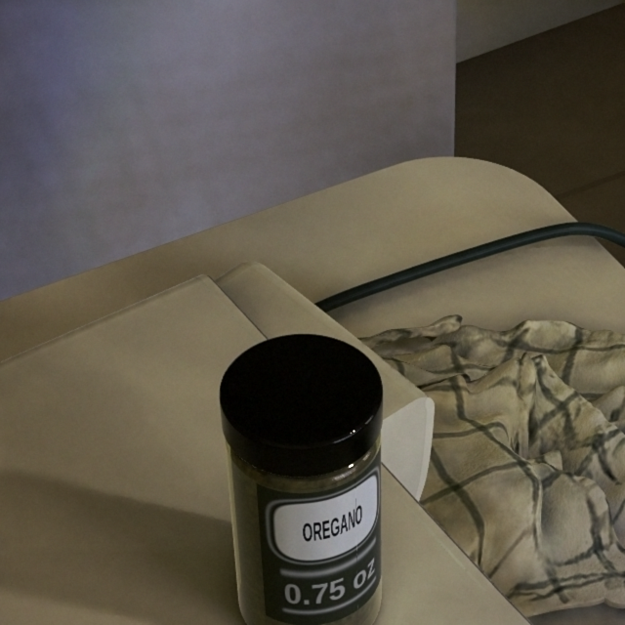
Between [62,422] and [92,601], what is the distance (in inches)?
3.01

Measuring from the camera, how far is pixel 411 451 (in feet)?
2.065

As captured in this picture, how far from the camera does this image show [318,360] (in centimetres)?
49.9

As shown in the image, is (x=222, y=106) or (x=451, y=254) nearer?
(x=451, y=254)

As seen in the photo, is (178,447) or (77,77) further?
(77,77)

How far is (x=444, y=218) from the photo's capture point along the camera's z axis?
1164mm

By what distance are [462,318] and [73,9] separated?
0.779 metres

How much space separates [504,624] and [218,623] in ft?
0.282

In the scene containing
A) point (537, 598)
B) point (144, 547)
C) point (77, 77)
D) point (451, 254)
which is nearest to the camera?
point (144, 547)

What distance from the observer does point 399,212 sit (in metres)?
1.170

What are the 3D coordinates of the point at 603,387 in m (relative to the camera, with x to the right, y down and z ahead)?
(0.167, 0.043, 1.043)

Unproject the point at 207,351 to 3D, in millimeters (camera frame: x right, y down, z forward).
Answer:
(-36, 13, 629)

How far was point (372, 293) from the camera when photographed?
109.6 cm

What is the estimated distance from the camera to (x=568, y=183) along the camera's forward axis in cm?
239.2

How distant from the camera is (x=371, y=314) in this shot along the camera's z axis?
3.601 ft

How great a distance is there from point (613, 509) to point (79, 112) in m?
0.963

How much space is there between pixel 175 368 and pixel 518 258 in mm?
542

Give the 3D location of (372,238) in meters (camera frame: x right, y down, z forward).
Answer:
(0.038, -0.047, 1.151)

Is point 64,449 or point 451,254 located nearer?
point 64,449

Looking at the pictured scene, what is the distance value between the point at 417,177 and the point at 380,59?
2.493 feet

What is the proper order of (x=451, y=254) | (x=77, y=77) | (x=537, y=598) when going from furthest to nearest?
(x=77, y=77)
(x=451, y=254)
(x=537, y=598)

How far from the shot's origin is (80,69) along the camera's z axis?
175.9 cm

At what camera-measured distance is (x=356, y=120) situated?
6.466ft
